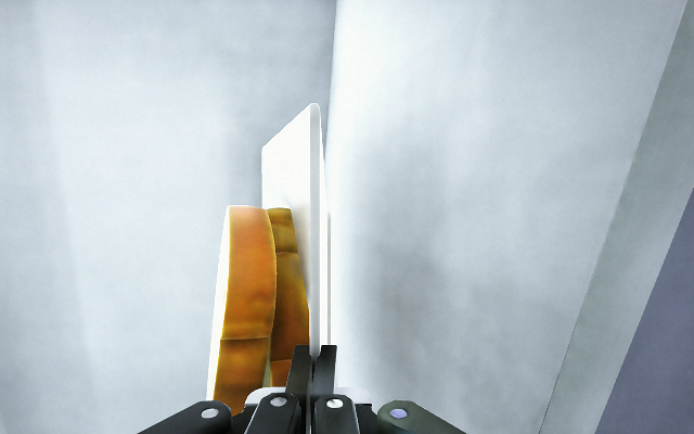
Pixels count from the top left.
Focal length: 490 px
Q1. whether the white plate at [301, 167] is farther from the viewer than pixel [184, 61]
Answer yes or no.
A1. No

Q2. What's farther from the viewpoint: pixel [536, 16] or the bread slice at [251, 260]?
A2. The bread slice at [251, 260]

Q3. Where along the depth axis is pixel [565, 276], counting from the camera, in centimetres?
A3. 12.2cm

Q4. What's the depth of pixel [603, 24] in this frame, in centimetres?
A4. 10.8cm

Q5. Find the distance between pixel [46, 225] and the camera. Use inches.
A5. 14.6in

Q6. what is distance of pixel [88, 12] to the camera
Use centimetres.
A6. 32.1cm

